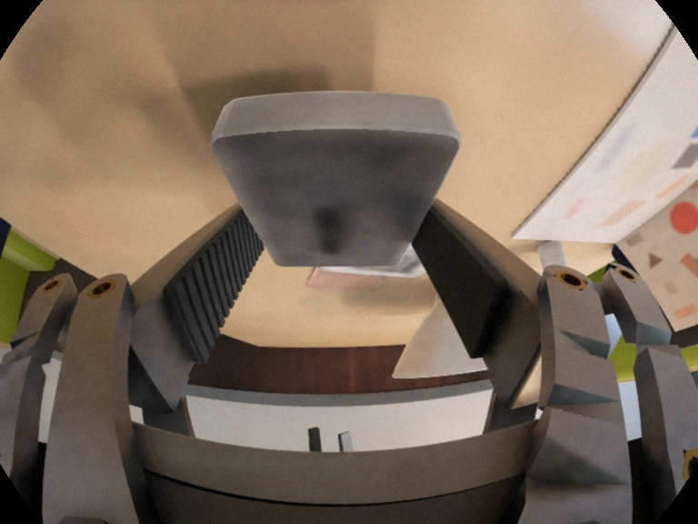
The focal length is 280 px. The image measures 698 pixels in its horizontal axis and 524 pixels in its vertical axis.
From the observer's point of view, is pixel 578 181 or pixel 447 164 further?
pixel 578 181

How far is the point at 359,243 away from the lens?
0.357 feet

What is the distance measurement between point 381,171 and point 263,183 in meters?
0.03

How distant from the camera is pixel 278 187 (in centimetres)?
7.3

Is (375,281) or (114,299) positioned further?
(375,281)

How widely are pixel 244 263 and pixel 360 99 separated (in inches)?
2.34

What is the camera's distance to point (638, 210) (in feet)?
0.45

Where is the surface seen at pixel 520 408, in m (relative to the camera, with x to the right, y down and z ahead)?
(0.035, 0.030, 0.043)

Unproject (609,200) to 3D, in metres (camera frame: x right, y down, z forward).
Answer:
(0.185, -0.044, 0.132)

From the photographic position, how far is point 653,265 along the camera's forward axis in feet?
0.52

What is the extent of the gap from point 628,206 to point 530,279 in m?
0.21

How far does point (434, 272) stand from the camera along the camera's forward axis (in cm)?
8.1

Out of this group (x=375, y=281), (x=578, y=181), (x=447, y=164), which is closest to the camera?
(x=447, y=164)

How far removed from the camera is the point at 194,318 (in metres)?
0.05

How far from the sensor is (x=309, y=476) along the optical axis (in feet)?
0.06

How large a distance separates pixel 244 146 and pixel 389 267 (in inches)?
6.99

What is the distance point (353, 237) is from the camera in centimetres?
10.4
